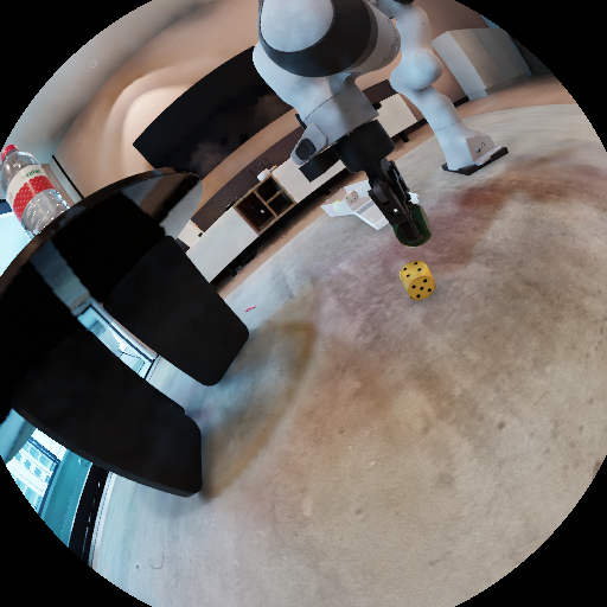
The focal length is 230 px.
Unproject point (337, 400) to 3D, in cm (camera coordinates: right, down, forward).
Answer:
(5.1, 14.7, 33.2)

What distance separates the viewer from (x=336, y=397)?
337 millimetres

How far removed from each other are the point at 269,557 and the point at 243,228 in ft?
5.499

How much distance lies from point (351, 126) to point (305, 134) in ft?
0.205

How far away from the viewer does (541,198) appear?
0.262m

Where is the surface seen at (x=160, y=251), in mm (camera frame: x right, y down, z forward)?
(-400, -144, 560)

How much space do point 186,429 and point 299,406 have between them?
319 millimetres

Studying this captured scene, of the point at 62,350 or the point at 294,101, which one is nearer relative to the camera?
the point at 294,101

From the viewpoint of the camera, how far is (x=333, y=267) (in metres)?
0.671

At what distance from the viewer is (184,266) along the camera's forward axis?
0.604 m

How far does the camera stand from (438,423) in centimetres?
20.7

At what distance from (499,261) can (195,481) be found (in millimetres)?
693

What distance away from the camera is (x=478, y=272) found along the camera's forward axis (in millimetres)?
302

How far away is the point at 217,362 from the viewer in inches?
25.12

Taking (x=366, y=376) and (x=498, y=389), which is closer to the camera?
(x=498, y=389)

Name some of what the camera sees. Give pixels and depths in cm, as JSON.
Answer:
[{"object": "yellow die", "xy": [423, 280], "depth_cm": 33.0}, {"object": "green die", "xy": [416, 210], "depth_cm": 28.0}, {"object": "water bottle", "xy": [59, 203], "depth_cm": 13.9}]

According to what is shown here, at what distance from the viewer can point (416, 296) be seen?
35.0 centimetres

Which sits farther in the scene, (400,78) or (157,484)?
(400,78)
